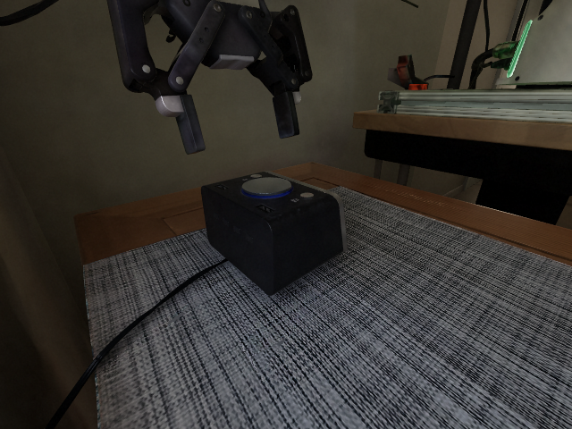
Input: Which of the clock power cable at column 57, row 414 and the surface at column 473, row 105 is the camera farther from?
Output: The surface at column 473, row 105.
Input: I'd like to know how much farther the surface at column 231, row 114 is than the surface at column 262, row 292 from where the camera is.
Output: Approx. 0.498 metres.
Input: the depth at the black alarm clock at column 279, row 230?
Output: Approx. 0.158 metres.
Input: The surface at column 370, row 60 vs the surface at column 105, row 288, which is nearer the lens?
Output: The surface at column 105, row 288.
